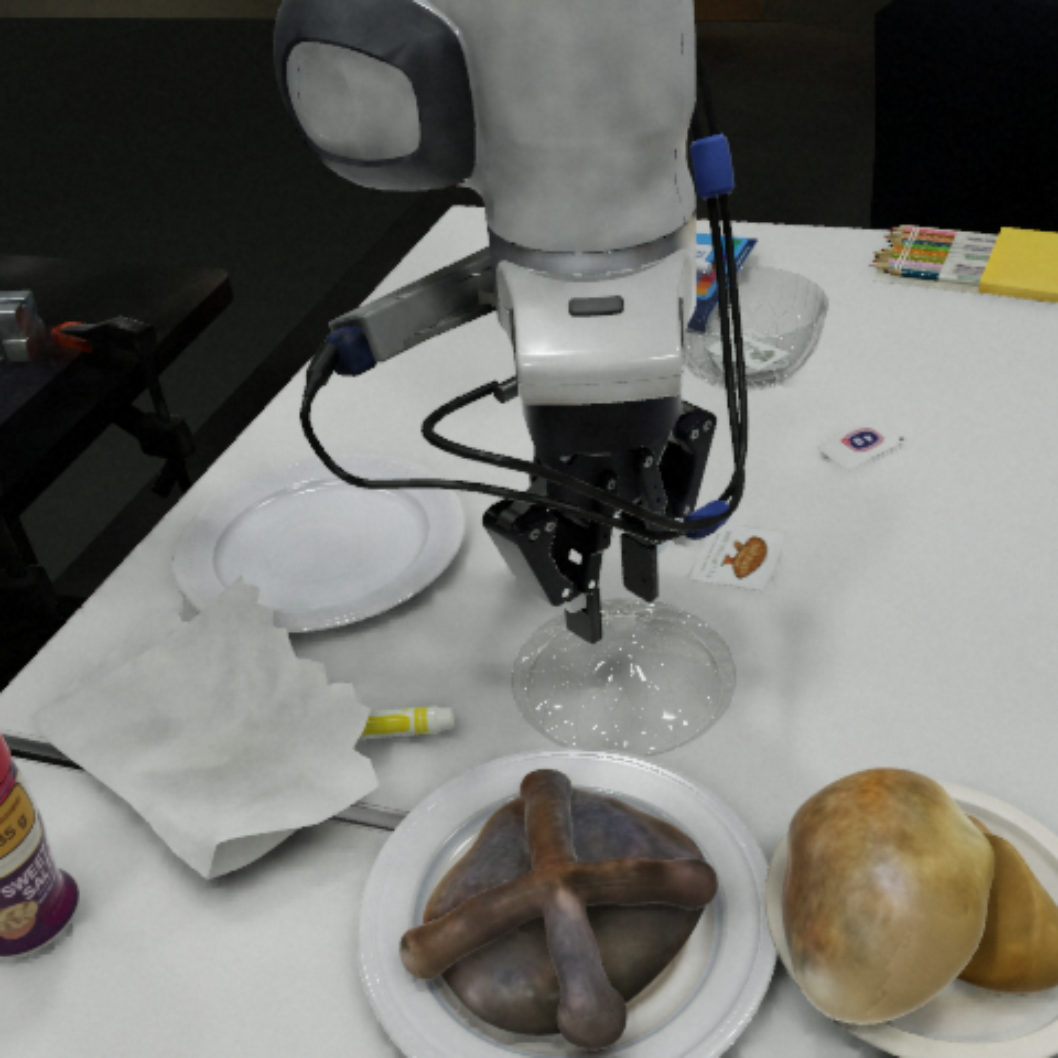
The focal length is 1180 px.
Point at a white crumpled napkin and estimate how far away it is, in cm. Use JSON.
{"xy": [184, 693], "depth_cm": 65.3}
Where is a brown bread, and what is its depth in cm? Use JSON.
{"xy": [527, 964], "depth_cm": 49.5}
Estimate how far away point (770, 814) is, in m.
0.580
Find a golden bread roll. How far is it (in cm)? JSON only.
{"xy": [898, 845], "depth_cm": 47.1}
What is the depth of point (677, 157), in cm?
46.2
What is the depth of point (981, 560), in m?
0.723
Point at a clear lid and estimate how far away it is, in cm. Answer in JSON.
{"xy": [649, 710], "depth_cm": 61.6}
